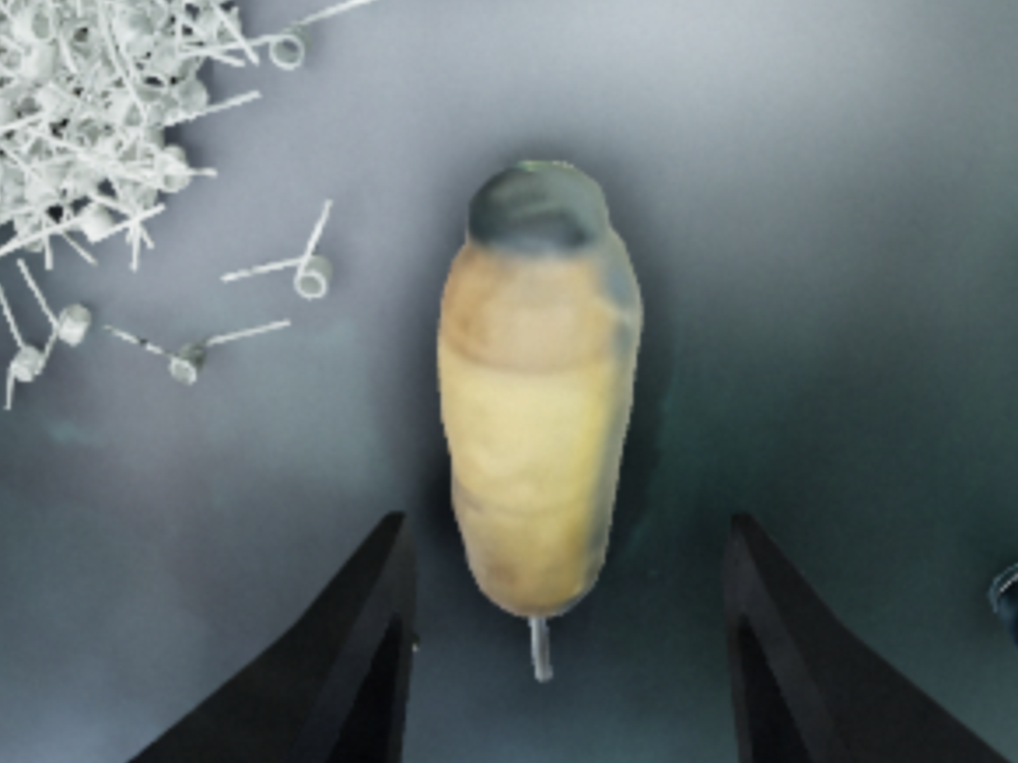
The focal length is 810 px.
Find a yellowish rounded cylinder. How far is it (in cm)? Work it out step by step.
Position in the image: (522, 505)
Edges: (440, 409), (625, 430)
Size in the image = sqrt((625 - 440)^2 + (430 - 409)^2) = 186 px
True size ≈ 2.4 cm
Distance = focal length * true size / size in the image = 810 * 2.4 / 186 = 10.5 cm
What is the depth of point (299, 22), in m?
0.090
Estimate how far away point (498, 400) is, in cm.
9.4
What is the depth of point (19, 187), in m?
0.096
